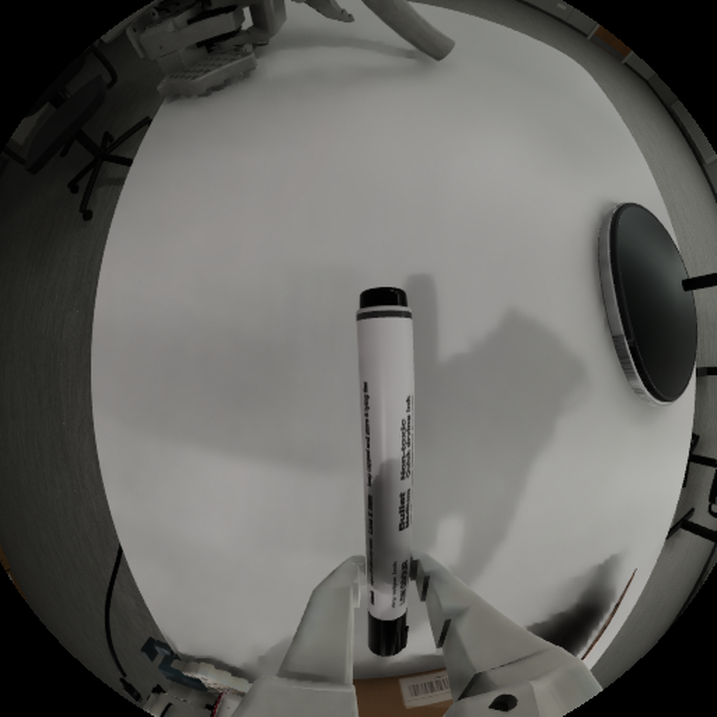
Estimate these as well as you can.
- From where the camera stands, is the white pen at x=374, y=338 or pixel x=440, y=231 closer?
1. pixel x=440, y=231
2. the white pen at x=374, y=338
- 2. the white pen at x=374, y=338
- Is pixel x=304, y=291 nearer than 0.1 meters to the camera or not?
1. No
2. Yes
- 1. No
- What's the 3D distance pixel x=184, y=130 to the white pen at x=374, y=338?
1. 0.22 meters
2. 0.32 meters
- 1. 0.22 meters
- What's the as-the-crow-flies distance from pixel x=317, y=185 to pixel x=311, y=136?
1. 0.08 meters
2. 0.04 meters
3. 0.02 meters
- 2. 0.04 meters
- How much is the distance from pixel x=455, y=518 to pixel x=440, y=231?
1. 0.25 meters
2. 0.16 meters
- 2. 0.16 meters
- Depth to pixel x=311, y=136, please.
1. 0.14 meters
2. 0.07 meters
3. 0.03 meters
4. 0.02 meters
- 1. 0.14 meters
- I need to know if pixel x=317, y=185 is closer than 0.065 meters to the camera.
1. Yes
2. No
- 2. No
